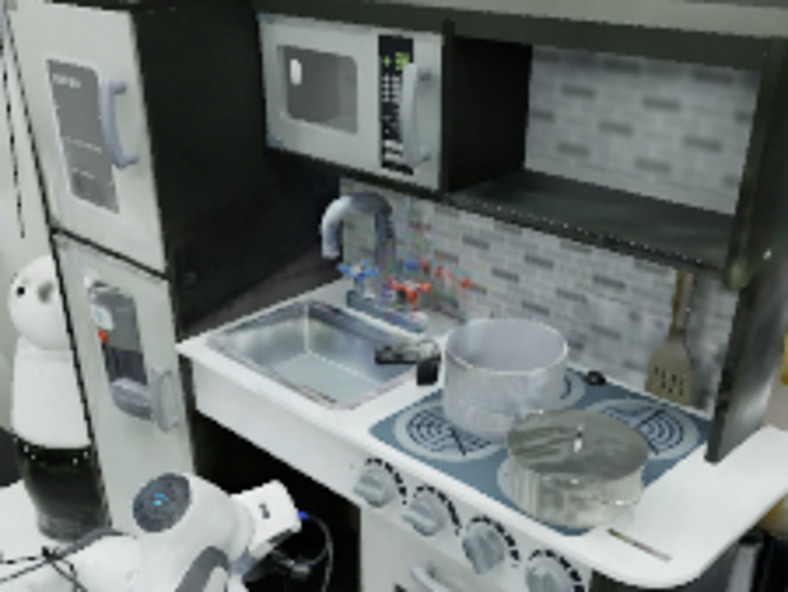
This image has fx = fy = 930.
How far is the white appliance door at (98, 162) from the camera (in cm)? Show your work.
Actual size ~ 28.4 cm
Endpoints: (67, 3), (116, 251)
Apparent size = sqrt((116 - 67)**2 + (251 - 3)**2) = 253 px
Depth = focal length * actual size / apparent size = 930 * 28.4 / 253 = 104.4 cm
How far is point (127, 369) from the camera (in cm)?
132.9
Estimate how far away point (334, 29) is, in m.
0.96
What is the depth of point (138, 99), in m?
1.00
